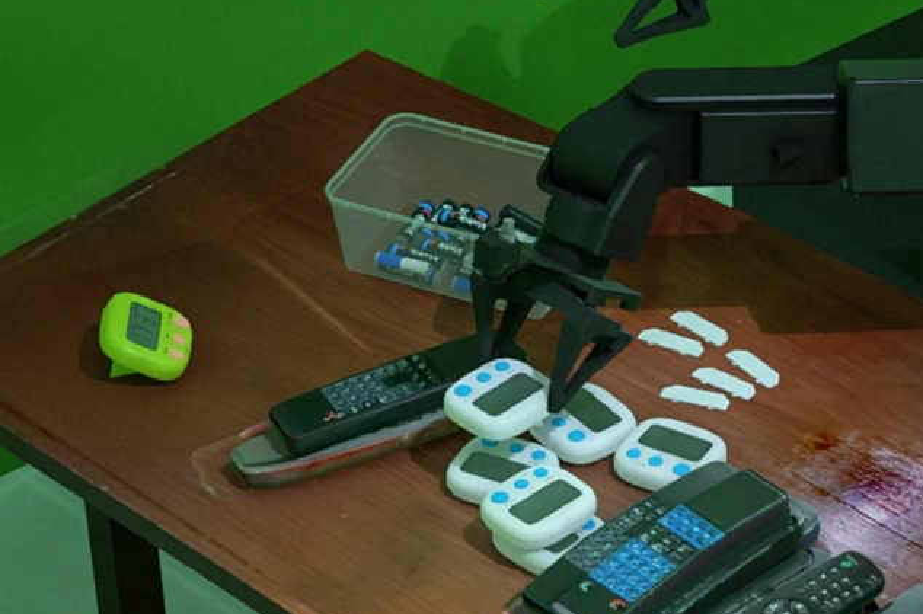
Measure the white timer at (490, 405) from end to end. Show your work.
True size ≈ 7.4 cm
Edges: (459, 424), (542, 374)
Size in the image = √((542 - 459)² + (424 - 374)²) = 97 px
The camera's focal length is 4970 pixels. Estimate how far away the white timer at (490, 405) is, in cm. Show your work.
Depth = focal length × true size / size in the image = 4970 × 7.4 / 97 = 379.2 cm
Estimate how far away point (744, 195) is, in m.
4.09
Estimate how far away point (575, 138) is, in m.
3.57
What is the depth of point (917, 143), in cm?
356.7
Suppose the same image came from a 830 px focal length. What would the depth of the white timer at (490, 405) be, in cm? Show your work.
Depth = focal length × true size / size in the image = 830 × 7.4 / 97 = 63.3 cm
